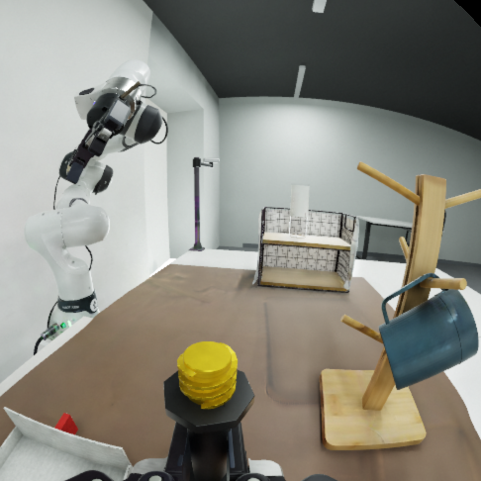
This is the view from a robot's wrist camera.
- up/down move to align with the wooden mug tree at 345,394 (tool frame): 4 in down
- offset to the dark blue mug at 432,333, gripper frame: 8 in right / 1 in up / 2 in forward
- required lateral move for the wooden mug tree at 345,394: right
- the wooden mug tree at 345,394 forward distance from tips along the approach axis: 8 in
